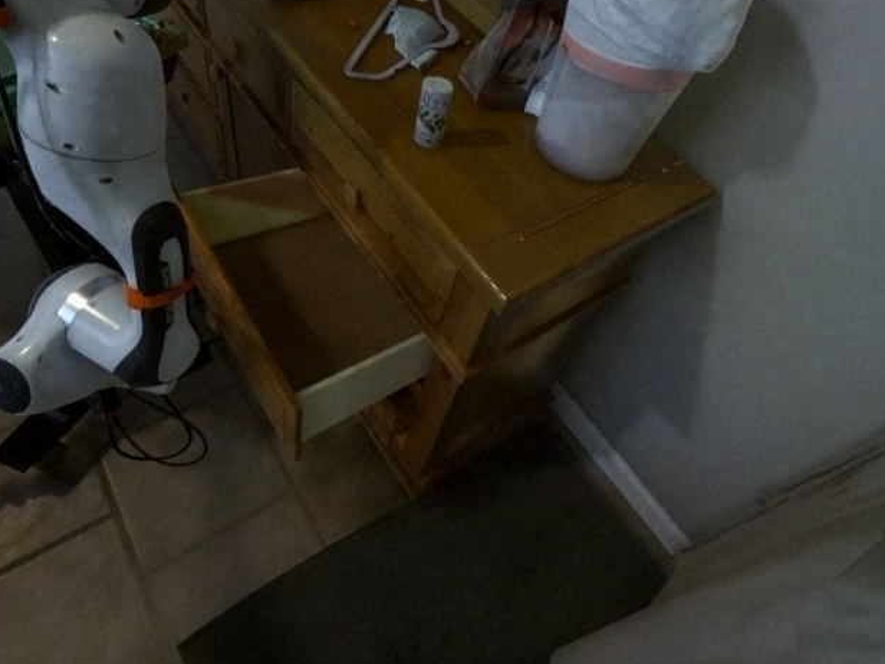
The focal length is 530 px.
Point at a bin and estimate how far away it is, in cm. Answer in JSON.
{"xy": [585, 125], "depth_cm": 75.0}
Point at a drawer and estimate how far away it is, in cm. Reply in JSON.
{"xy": [237, 28], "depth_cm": 109.4}
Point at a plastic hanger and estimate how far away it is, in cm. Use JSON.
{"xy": [380, 22], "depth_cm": 95.9}
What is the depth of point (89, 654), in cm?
95.0
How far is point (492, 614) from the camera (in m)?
1.153
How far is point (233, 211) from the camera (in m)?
1.085
